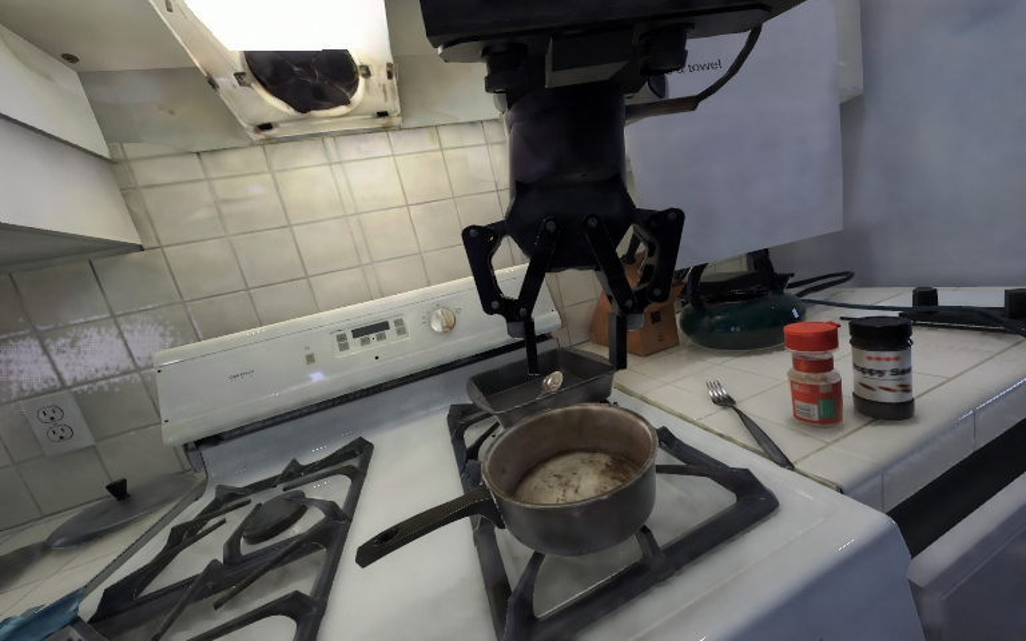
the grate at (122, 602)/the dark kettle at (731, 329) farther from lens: the dark kettle
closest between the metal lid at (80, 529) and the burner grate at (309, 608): the burner grate
